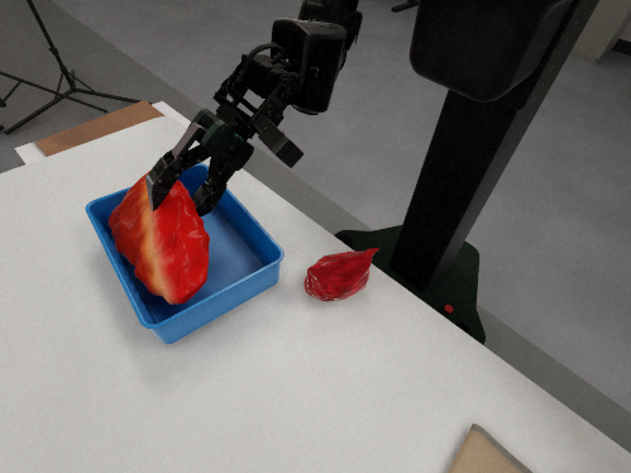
Q: depth check: the red package near (159, 256) beyond point (572, 310)?
Options: Yes | No
A: No
Q: depth from camera for the red bag near (334, 268)
Options: 25.6 cm | 94.5 cm | 49.2 cm | 13.3 cm
A: 49.2 cm
Q: Camera distance of point (574, 321)?
Options: 79.4 cm | 43.6 cm | 144.4 cm
A: 144.4 cm
Q: Work out how far point (538, 29) is from the camera's viewpoint.
Options: 30.4 cm | 47.1 cm
A: 47.1 cm
Q: Is point (245, 295) more in the foreground than point (373, 436)?
Options: Yes | No
A: No
Q: Tell me the distance between the camera and point (629, 383).
Options: 225.9 cm | 127.8 cm
A: 127.8 cm
Q: what is distance of point (249, 299) to the camera
Options: 54.0 cm | 29.6 cm
A: 54.0 cm
